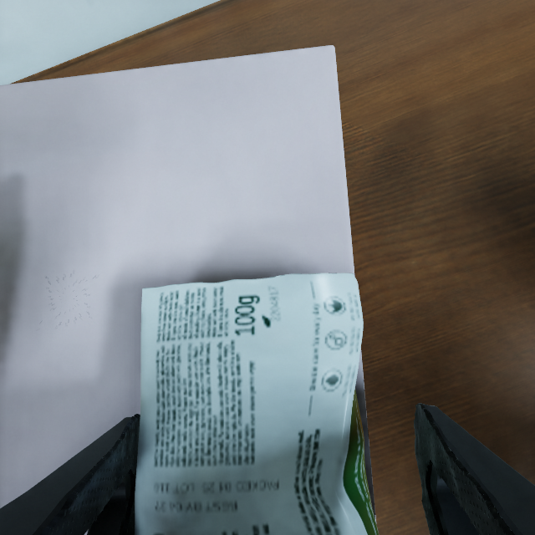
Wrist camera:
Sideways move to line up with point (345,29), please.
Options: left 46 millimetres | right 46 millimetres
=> right 46 millimetres
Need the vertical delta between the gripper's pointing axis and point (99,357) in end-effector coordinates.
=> up 5 millimetres
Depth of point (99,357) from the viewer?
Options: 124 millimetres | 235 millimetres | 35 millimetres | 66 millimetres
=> 124 millimetres
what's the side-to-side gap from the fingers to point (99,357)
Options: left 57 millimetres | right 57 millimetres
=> left 57 millimetres
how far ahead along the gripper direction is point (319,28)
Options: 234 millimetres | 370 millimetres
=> 234 millimetres
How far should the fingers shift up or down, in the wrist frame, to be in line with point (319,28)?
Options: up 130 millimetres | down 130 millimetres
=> up 130 millimetres
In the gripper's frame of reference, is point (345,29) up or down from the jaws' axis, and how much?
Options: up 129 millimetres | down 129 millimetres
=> up 129 millimetres
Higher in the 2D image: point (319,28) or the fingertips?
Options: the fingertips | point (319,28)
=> point (319,28)
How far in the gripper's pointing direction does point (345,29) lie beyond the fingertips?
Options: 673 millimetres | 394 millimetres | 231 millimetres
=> 231 millimetres
